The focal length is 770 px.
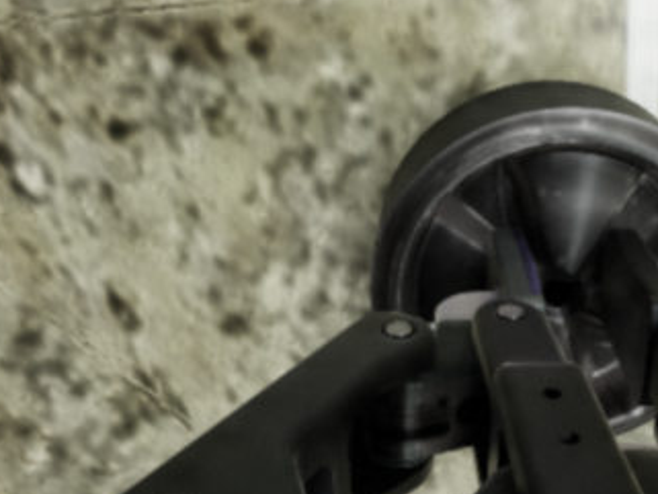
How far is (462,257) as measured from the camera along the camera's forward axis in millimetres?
167

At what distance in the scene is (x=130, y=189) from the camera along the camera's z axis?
20.2 centimetres

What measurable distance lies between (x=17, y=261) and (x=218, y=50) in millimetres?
80

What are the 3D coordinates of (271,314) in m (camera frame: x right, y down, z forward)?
(-0.015, 0.018, 0.212)

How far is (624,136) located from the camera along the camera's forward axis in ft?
0.491

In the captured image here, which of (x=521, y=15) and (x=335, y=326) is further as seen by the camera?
(x=335, y=326)

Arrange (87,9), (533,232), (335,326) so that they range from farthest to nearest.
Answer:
(335,326) → (87,9) → (533,232)

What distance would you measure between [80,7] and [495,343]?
12.9 cm

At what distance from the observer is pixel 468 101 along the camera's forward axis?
181 mm

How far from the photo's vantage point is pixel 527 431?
3.39 inches

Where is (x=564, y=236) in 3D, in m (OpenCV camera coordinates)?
(0.051, -0.002, 0.161)

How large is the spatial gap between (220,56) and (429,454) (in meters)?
0.109

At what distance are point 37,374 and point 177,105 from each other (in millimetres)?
90

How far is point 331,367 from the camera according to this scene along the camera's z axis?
0.360 feet

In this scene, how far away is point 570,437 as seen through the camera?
0.281 feet

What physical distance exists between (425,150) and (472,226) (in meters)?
0.020

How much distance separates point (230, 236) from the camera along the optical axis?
0.204 metres

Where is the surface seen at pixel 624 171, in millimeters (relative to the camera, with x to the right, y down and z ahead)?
(63, -16, 157)

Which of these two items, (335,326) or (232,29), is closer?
(232,29)

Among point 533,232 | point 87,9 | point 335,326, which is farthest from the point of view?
point 335,326

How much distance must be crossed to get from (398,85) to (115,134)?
0.070 m

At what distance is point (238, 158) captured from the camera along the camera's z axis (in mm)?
195
